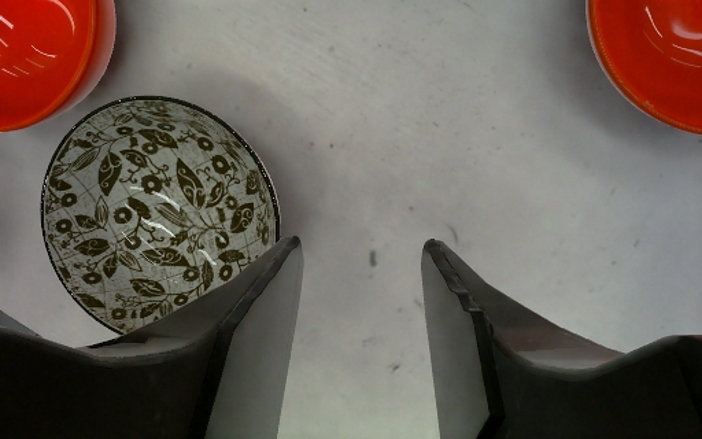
what is distance of point <217, 44> to the camera
Around 0.289 m
From the viewpoint of this shot, is point <392, 210> under 0.1 m away?
No
the depth at point <292, 11>?
Around 0.281 m
Say the depth of point <156, 264>.
Around 0.296 m
